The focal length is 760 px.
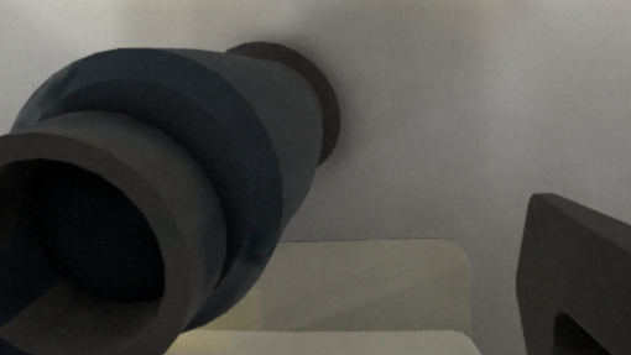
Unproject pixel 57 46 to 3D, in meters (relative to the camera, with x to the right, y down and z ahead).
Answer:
(-0.091, -0.046, 0.268)

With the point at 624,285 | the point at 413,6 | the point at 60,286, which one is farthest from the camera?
the point at 413,6

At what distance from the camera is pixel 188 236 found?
7.8 cm

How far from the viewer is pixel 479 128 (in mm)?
273

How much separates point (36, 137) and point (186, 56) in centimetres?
2.9

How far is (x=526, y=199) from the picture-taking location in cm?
27.6

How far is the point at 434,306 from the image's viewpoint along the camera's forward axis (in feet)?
0.912

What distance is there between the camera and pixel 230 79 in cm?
10.1

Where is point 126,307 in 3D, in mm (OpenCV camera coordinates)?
(-23, 16, 94)

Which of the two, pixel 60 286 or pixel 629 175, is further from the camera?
pixel 629 175

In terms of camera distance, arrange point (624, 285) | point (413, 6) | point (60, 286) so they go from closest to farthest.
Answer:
point (624, 285)
point (60, 286)
point (413, 6)

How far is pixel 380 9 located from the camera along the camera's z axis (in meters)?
0.268

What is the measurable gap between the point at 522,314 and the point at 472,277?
19.0 centimetres

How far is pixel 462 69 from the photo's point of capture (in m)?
0.271

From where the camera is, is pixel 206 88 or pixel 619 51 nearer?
pixel 206 88

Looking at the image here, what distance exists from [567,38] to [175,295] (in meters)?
0.227

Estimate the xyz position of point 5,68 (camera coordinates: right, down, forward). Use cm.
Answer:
(-10.9, -3.8, 26.9)

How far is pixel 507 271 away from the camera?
0.278 m

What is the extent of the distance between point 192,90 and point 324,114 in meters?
0.174

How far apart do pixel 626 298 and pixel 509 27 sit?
22.0 centimetres

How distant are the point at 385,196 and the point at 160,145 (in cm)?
19.3

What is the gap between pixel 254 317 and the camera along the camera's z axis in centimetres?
27.7

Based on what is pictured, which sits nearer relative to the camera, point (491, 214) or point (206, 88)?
point (206, 88)
